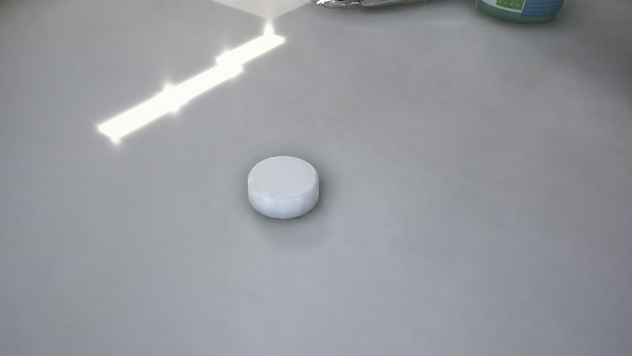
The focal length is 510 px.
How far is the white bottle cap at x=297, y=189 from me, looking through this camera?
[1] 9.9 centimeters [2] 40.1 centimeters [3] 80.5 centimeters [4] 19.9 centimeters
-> [4]
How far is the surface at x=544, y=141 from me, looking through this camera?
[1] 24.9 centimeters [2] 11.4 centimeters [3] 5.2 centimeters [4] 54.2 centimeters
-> [1]
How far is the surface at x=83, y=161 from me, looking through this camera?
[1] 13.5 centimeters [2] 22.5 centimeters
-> [2]
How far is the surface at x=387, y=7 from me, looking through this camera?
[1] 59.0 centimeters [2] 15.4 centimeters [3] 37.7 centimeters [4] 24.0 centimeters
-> [3]
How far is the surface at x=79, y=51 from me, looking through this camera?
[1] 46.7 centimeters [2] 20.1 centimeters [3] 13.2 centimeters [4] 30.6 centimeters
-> [4]
